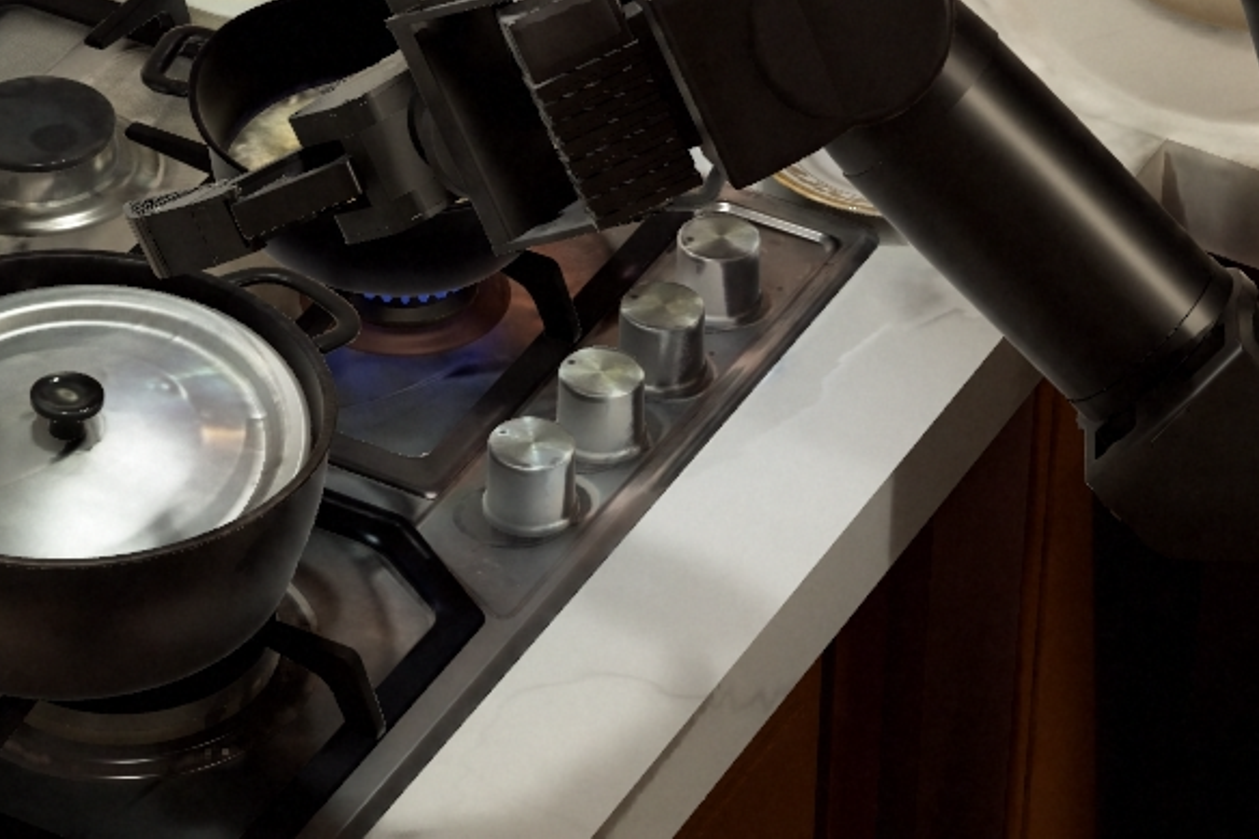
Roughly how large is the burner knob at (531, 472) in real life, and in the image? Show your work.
True size ≈ 5.3 cm
Edges: (531, 416), (531, 536)
Size in the image = 536 − 416 = 120 px
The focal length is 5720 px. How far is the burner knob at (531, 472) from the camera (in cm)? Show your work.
Distance from the camera = focal length × true size ÷ size in the image = 5720 × 5.3 ÷ 120 = 252.6 cm
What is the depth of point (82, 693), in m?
2.312
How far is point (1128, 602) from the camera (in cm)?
306.4
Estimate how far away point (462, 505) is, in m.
2.504
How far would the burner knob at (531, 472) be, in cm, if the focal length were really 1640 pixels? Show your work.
Distance from the camera = focal length × true size ÷ size in the image = 1640 × 5.3 ÷ 120 = 72.4 cm
